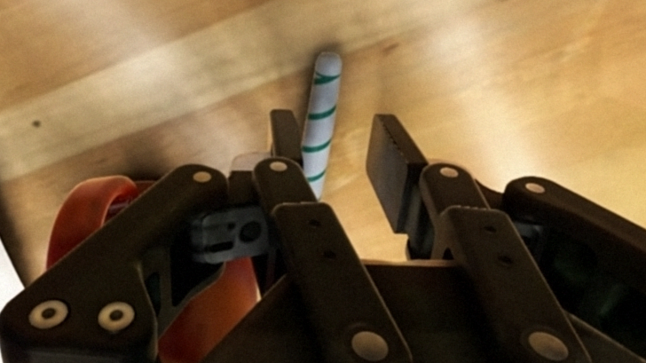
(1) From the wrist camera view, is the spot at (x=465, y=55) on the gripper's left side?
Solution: No.
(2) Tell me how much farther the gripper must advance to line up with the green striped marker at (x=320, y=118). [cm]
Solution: 0.6 cm.
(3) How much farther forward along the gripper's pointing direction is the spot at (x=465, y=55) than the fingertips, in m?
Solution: 0.011 m.
